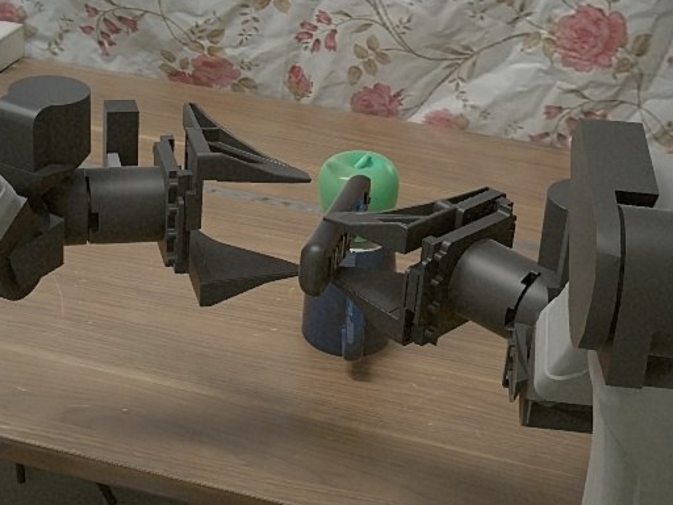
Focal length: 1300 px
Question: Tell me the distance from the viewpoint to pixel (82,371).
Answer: ~112 cm

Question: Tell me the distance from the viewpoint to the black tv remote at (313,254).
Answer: ~89 cm

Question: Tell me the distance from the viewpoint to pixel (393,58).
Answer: ~159 cm

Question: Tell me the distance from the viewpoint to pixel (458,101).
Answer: ~161 cm

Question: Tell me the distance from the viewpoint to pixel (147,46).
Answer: ~166 cm

